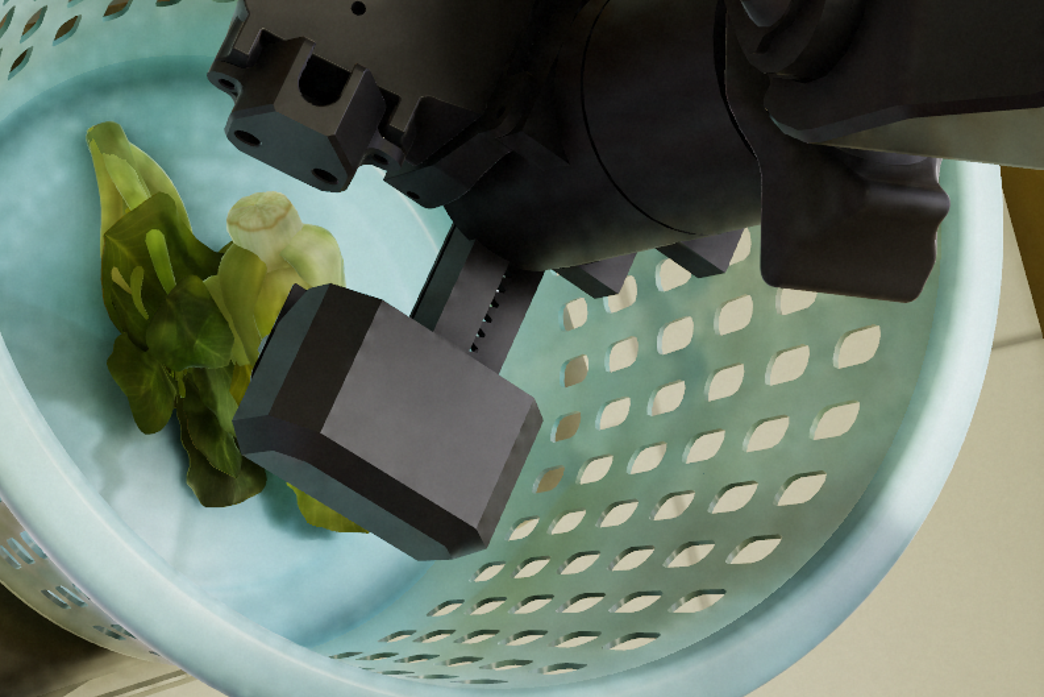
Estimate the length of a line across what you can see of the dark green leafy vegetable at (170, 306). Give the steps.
Physical size ≈ 11.2 cm
Opposite edges: (148, 155), (198, 499)
Size in the image = √((198 − 148)² + (499 − 155)²) = 348 px
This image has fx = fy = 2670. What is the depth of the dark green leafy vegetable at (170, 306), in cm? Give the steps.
Depth = focal length × physical size ÷ size in the image = 2670 × 11.2 ÷ 348 = 85.9 cm
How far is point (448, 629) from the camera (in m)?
0.787
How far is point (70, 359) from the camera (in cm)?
85.6
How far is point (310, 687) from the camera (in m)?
0.599
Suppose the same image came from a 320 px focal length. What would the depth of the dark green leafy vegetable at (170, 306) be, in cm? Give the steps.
Depth = focal length × physical size ÷ size in the image = 320 × 11.2 ÷ 348 = 10.3 cm
